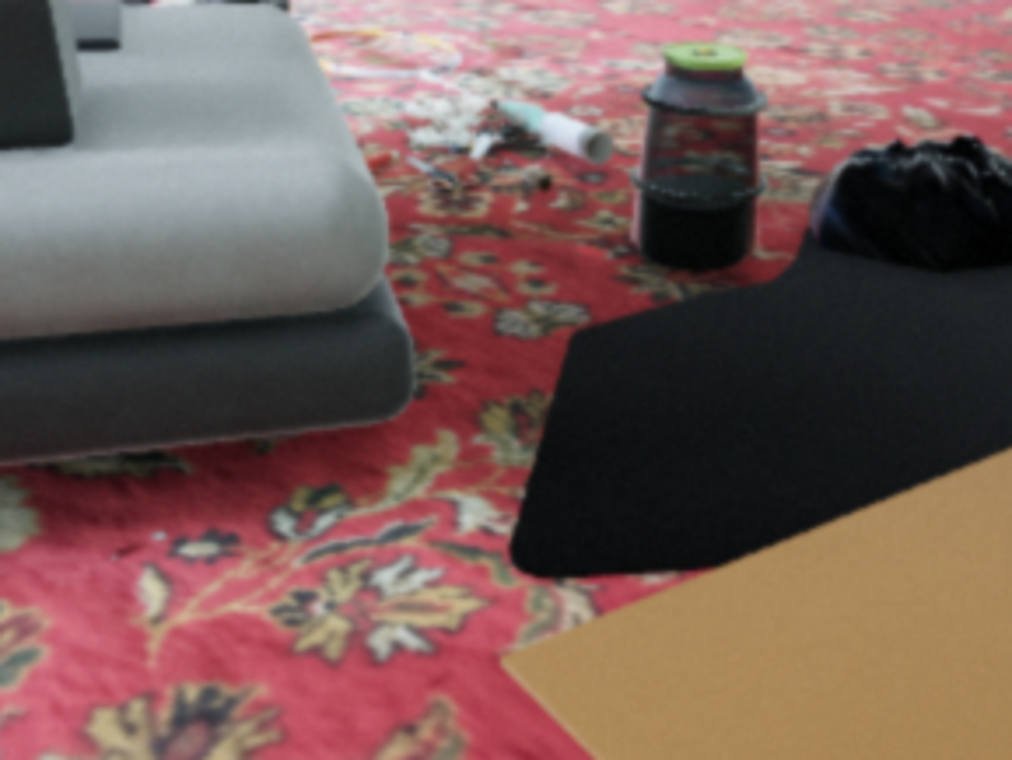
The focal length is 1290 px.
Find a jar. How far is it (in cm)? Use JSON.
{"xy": [705, 232], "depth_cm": 109.1}
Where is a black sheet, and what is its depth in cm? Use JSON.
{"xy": [842, 348], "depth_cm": 98.6}
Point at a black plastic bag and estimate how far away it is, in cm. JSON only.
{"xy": [919, 187], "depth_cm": 112.5}
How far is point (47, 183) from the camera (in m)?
0.653
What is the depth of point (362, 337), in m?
0.724
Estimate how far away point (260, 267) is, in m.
0.686
